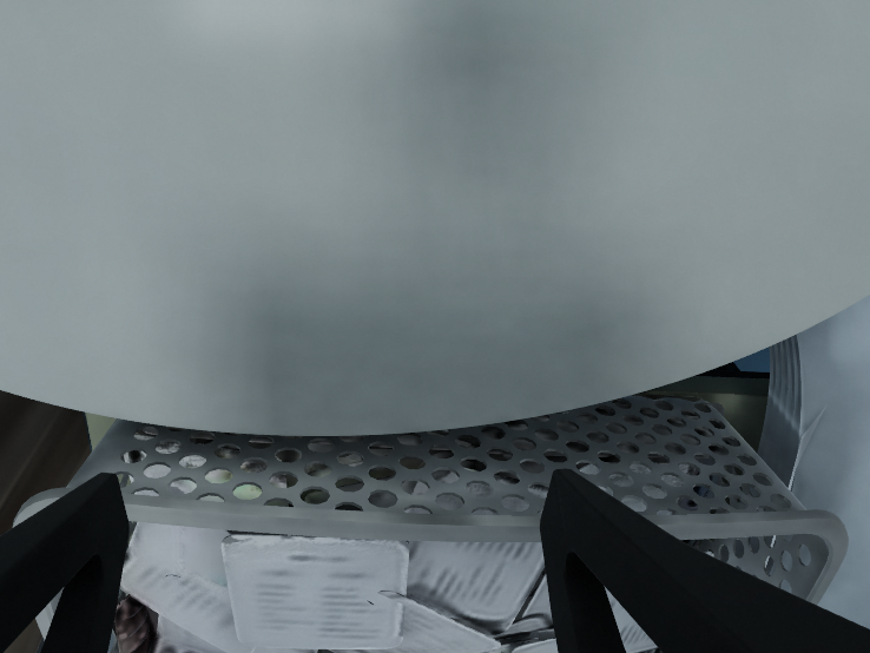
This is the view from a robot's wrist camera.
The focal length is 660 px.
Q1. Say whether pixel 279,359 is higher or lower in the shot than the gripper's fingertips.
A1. Higher.

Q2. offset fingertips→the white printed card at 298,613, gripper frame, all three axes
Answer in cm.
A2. Left 1.6 centimetres / down 12.5 centimetres / forward 7.0 centimetres.

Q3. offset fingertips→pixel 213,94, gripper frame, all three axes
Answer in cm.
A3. Left 3.1 centimetres / up 5.7 centimetres / forward 8.1 centimetres.

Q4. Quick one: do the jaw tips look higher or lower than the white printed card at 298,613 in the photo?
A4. Higher.

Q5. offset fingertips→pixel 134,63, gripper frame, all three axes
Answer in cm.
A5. Left 5.1 centimetres / up 6.7 centimetres / forward 8.1 centimetres.

